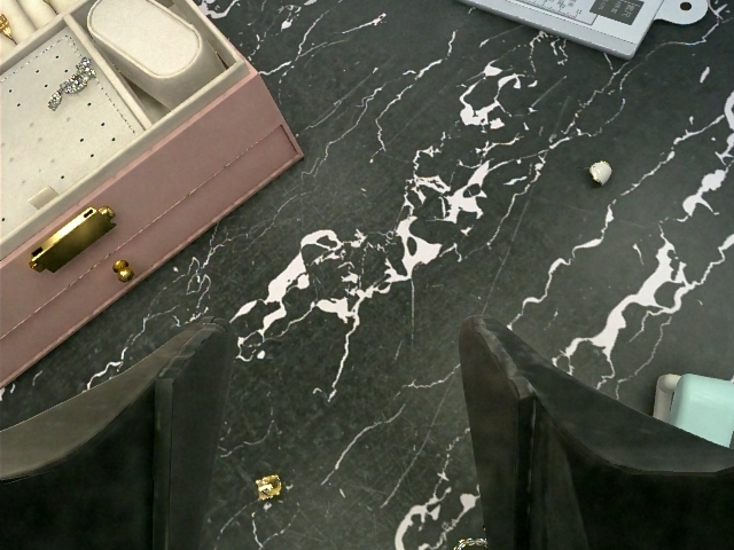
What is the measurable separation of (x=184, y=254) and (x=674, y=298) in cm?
25.3

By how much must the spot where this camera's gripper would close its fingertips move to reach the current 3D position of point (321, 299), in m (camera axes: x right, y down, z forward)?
(-0.019, 0.006, 0.204)

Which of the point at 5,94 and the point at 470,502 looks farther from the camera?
the point at 5,94

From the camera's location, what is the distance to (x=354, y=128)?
377mm

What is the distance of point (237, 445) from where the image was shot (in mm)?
329

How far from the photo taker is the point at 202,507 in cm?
12.7

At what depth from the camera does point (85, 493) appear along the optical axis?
8.1 cm

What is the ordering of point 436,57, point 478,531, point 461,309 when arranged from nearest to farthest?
point 478,531, point 461,309, point 436,57

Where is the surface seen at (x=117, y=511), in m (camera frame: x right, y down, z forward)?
(-0.034, 0.033, 0.092)

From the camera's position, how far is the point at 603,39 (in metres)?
0.362

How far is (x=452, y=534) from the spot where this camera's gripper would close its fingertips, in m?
0.194

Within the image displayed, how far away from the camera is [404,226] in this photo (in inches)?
13.82

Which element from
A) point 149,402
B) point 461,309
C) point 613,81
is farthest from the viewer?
point 613,81

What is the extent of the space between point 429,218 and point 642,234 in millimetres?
105

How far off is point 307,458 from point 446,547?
75 millimetres

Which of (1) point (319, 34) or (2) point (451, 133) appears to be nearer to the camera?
(2) point (451, 133)

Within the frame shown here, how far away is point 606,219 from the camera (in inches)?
13.06

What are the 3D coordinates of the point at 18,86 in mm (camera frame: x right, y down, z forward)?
(-173, -94, 333)

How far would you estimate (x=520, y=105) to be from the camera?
36.2 centimetres

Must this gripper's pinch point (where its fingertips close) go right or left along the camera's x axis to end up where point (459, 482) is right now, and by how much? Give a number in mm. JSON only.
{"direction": "right", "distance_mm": 46}

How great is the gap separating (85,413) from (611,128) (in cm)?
31.9

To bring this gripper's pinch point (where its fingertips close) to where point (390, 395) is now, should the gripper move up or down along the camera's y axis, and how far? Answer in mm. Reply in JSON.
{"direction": "down", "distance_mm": 51}

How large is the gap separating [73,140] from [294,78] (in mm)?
137

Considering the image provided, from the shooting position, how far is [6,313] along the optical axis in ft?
1.047

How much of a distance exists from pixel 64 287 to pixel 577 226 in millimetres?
256

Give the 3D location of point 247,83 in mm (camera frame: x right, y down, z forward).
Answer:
(-54, -87, 304)

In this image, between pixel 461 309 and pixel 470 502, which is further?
pixel 461 309
